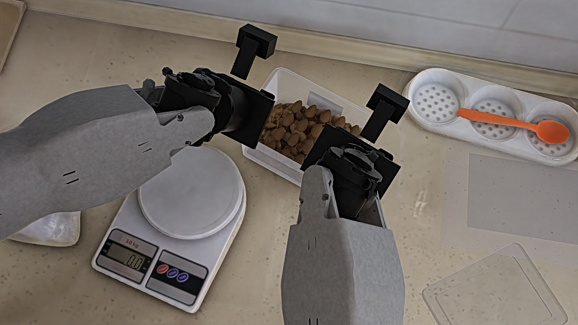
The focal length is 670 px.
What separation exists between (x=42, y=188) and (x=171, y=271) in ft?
0.967

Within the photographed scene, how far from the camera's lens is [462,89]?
1.043 metres

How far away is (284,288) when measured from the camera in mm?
651

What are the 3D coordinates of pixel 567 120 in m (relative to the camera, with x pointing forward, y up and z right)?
(1.048, 0.065, 0.433)

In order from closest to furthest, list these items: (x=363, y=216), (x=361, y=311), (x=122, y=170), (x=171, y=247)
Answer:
(x=361, y=311)
(x=122, y=170)
(x=363, y=216)
(x=171, y=247)

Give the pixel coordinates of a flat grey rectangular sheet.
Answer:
(519, 198)

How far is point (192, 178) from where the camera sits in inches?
36.40

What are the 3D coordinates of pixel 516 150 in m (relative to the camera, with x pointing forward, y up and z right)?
(1.017, 0.017, 0.343)

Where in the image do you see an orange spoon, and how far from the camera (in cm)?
(560, 133), 103.3 cm

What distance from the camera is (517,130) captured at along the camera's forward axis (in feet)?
3.395

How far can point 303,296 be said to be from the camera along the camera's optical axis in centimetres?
63.3

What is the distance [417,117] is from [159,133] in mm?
485

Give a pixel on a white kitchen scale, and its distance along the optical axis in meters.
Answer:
[165, 254], 0.896 meters

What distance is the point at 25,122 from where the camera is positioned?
2.172 feet

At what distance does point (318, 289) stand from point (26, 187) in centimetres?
28.5

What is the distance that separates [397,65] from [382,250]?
0.489m

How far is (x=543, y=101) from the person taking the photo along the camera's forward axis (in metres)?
1.034

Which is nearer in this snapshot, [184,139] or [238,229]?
[184,139]

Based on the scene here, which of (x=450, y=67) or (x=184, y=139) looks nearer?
(x=184, y=139)

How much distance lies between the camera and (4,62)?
102.0 cm
